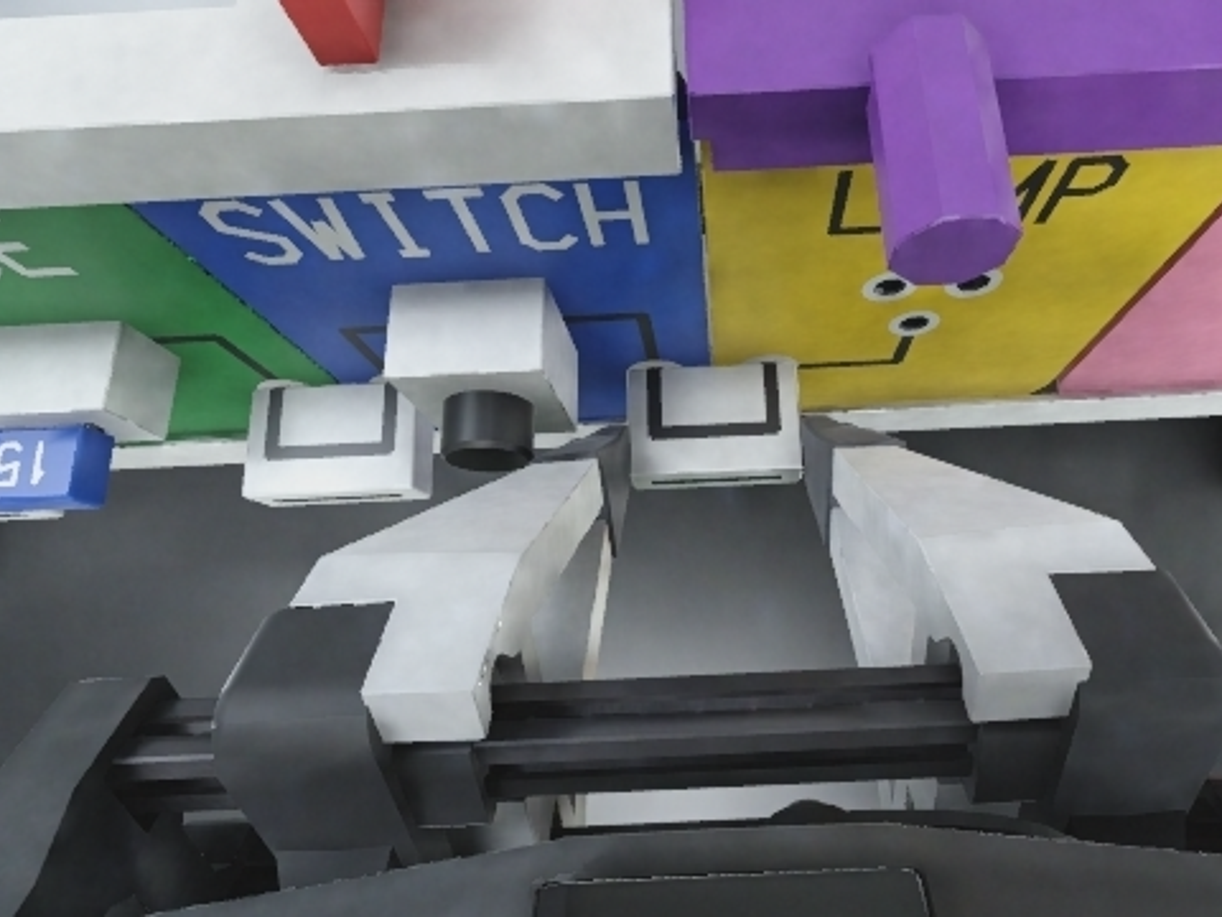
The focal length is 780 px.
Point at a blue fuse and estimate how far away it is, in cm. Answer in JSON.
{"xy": [70, 464], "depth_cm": 13.6}
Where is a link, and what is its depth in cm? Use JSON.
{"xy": [737, 406], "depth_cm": 16.2}
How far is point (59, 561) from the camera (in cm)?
24.2
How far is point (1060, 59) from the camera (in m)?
0.089
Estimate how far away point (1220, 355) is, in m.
0.174
